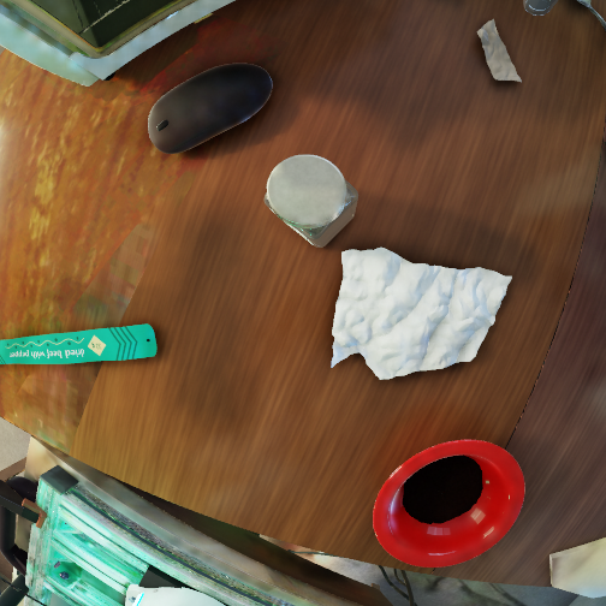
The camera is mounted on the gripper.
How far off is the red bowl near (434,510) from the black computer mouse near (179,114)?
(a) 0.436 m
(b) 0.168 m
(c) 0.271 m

a

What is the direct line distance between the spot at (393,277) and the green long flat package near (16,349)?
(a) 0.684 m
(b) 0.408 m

b

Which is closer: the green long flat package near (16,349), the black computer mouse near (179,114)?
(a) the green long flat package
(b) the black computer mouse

b

